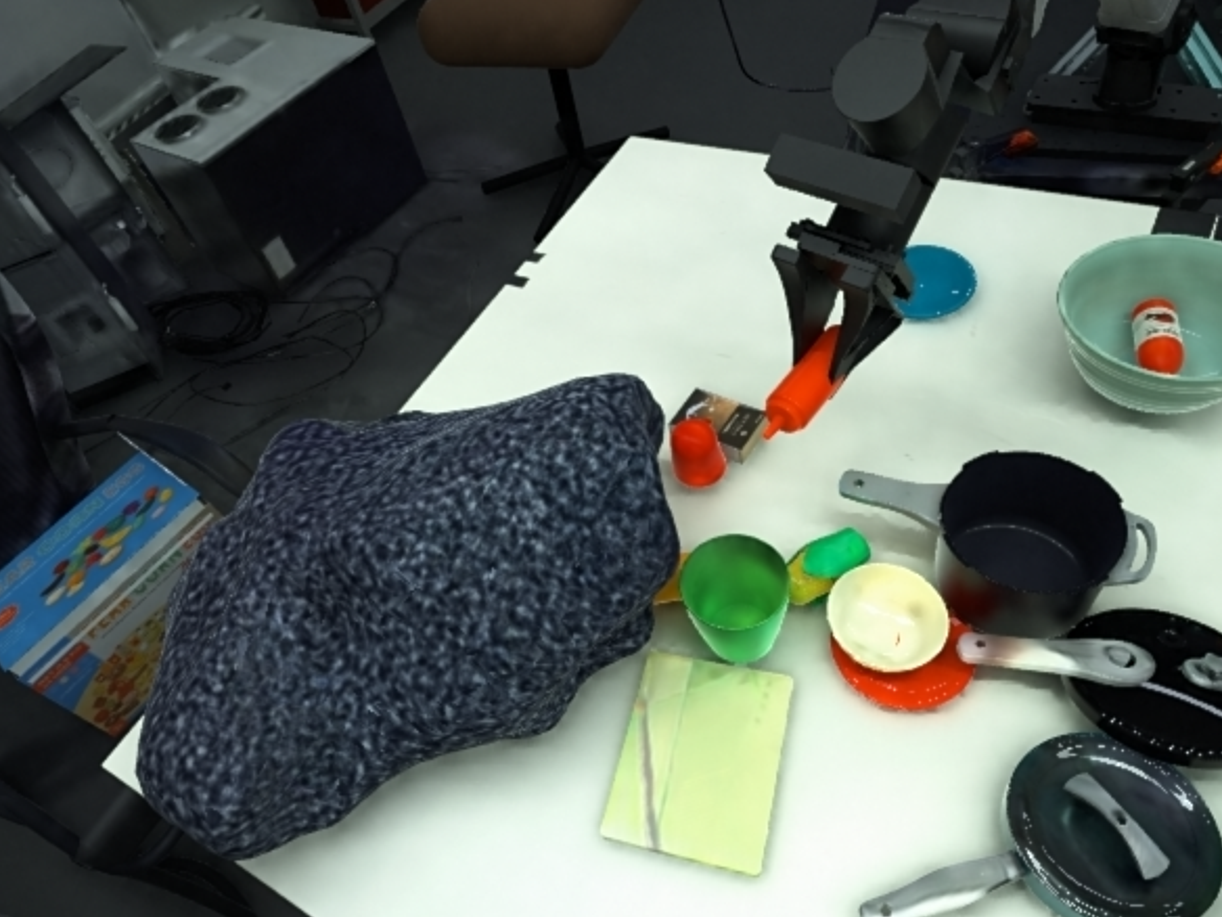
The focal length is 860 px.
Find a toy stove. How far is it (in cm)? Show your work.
Position in the image: (241, 172)
Edge pixels: (175, 210), (384, 70)
Size in pixels = sqrt((384 - 175)**2 + (210 - 70)**2) = 252 px
Actual size ~ 67.4 cm
Depth = focal length * actual size / size in pixels = 860 * 67.4 / 252 = 230.0 cm
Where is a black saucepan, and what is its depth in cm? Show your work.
Position in the image: (1028, 578)
Edge pixels: (937, 581), (1064, 459)
Size in pixels = sqrt((1064 - 937)**2 + (581 - 459)**2) = 176 px
Actual size ~ 12.2 cm
Depth = focal length * actual size / size in pixels = 860 * 12.2 / 176 = 59.6 cm
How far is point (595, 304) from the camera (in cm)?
93.1
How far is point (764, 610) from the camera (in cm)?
66.1
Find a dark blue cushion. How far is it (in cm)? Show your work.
Position in the image: (277, 675)
Edge pixels: (148, 696), (658, 471)
Size in pixels = sqrt((658 - 148)**2 + (696 - 471)**2) = 557 px
Actual size ~ 37.5 cm
Depth = focal length * actual size / size in pixels = 860 * 37.5 / 557 = 57.9 cm
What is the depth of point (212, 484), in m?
1.977
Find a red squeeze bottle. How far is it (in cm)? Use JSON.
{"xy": [789, 415], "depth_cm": 62.8}
